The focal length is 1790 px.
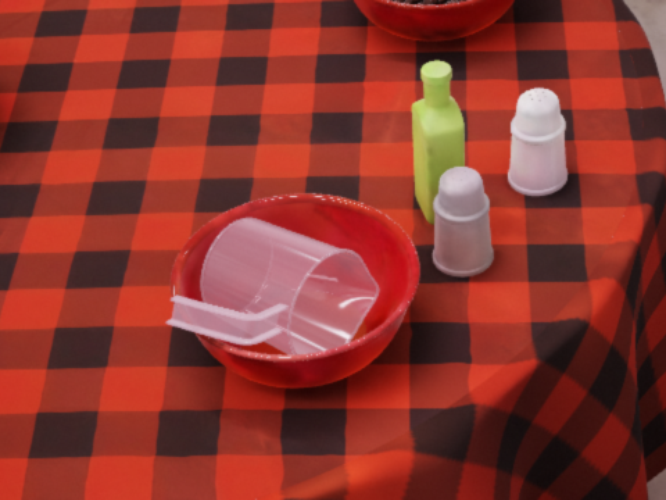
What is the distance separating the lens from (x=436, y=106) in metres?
1.219

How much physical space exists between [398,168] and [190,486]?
335 millimetres

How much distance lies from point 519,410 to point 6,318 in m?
0.357

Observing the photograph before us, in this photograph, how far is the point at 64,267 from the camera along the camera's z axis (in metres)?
1.267

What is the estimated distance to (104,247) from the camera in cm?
128.0

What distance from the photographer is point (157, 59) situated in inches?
57.51

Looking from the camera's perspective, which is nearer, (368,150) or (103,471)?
(103,471)

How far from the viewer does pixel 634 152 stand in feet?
4.317

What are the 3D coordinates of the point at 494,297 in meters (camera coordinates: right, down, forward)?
(0.109, 0.032, 1.206)

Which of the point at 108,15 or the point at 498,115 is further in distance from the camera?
the point at 108,15

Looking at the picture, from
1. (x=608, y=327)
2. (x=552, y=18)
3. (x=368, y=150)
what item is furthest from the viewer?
(x=552, y=18)

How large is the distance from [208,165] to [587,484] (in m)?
0.365

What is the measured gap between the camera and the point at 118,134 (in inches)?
54.53

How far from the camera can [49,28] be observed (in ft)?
4.952

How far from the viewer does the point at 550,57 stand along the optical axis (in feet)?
4.651

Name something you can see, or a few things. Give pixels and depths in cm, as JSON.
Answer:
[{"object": "red bowl", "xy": [398, 25], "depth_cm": 141.7}, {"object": "grey shaker", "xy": [464, 217], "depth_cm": 119.6}, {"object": "white shaker", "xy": [539, 120], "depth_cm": 125.0}, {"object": "green bottle", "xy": [439, 140], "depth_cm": 122.3}]

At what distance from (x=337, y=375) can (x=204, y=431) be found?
9.2 centimetres

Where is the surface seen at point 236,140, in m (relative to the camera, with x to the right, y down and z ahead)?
(-0.074, -0.083, 1.366)
